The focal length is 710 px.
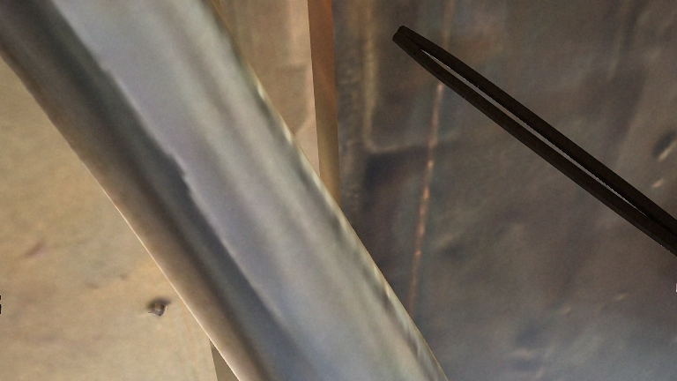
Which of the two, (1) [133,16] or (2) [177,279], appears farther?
(2) [177,279]

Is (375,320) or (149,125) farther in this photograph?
(375,320)

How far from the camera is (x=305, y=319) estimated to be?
0.542 feet

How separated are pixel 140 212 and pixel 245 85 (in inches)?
1.31

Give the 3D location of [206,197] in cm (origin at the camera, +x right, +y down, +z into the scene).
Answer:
(-2.6, 0.1, 14.0)

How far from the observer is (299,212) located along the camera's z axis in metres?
0.155

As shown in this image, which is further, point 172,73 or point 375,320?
point 375,320

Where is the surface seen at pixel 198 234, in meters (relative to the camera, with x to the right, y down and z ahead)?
(-0.028, 0.009, 0.145)

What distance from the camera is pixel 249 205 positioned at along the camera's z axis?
5.73 inches

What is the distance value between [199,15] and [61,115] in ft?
0.101

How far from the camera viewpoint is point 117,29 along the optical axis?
118mm

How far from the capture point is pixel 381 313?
18.4 cm

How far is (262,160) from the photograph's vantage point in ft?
0.476

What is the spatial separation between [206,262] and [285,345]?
0.031 meters

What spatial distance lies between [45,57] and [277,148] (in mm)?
49

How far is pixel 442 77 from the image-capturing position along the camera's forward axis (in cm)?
14.1

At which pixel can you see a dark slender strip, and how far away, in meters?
(410, 41), 0.148 meters

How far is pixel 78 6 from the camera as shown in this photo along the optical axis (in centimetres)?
11.3
